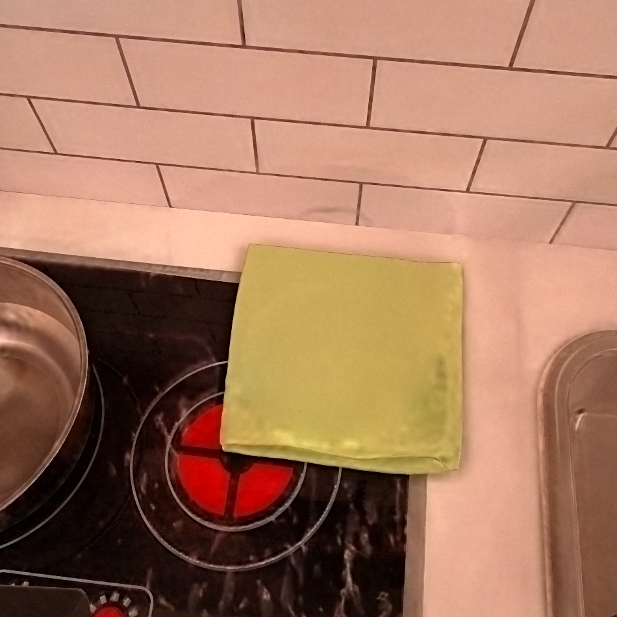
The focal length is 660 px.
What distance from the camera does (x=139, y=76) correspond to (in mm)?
272

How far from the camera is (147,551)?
10.64 inches

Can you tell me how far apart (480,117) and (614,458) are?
203 millimetres

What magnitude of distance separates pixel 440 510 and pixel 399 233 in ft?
0.463

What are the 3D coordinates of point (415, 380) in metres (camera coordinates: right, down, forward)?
(0.048, 0.033, 0.298)

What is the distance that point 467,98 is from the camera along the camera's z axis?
0.261m

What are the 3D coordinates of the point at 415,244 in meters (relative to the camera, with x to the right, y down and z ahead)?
(0.056, -0.033, 0.342)

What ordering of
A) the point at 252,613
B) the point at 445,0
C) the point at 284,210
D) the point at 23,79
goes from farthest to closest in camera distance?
the point at 284,210 → the point at 23,79 → the point at 252,613 → the point at 445,0

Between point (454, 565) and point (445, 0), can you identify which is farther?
point (454, 565)

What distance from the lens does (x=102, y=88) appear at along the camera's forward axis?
0.921 ft

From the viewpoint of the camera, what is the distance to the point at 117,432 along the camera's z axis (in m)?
0.293

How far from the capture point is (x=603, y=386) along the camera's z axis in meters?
0.342

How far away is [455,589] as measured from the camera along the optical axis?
0.267 m

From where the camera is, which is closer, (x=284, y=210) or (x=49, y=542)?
(x=49, y=542)

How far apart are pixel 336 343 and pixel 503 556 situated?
0.377ft

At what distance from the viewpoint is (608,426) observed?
36.3cm

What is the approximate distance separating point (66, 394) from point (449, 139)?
20.3cm
